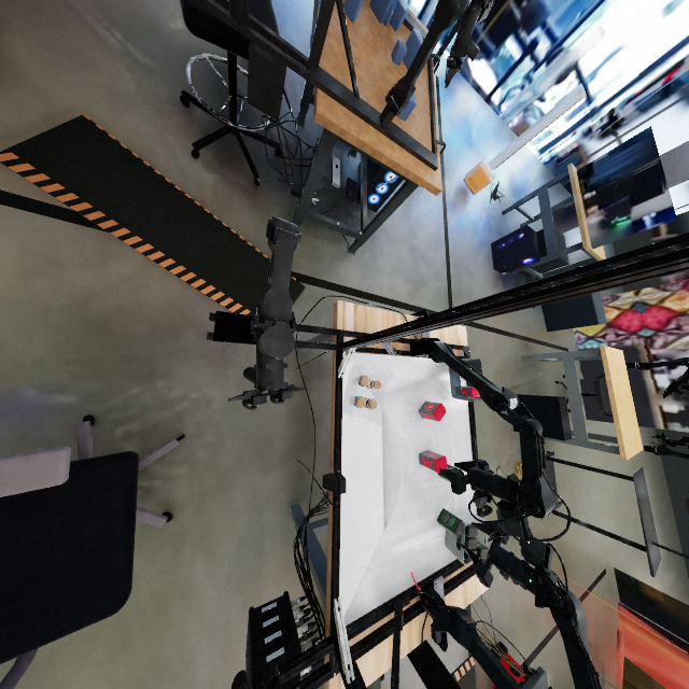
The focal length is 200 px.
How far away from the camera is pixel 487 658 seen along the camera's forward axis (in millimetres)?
558

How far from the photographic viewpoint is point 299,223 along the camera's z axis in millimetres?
1514

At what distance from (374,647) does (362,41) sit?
2.47 meters

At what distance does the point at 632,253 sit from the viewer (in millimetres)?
181

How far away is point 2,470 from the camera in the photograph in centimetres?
46.9

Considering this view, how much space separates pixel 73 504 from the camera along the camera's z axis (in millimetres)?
616

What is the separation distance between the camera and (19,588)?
0.55 m

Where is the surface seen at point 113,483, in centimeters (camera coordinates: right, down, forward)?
(-75.0, 45.3, 65.9)

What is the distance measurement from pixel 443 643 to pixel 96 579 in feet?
3.83

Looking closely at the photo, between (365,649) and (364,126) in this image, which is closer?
(365,649)

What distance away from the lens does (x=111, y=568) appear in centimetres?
63.2

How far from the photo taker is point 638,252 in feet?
0.58

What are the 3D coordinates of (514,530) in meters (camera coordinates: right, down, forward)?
(0.456, 0.500, 0.546)

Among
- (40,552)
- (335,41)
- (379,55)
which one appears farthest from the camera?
(379,55)

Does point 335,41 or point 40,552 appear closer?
point 40,552

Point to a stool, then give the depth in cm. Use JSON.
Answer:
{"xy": [243, 50], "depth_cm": 93.5}

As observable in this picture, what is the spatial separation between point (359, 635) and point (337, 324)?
0.98 metres

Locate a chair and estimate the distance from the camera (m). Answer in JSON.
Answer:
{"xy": [72, 580], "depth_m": 0.596}

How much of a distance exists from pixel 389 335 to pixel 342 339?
27.7cm
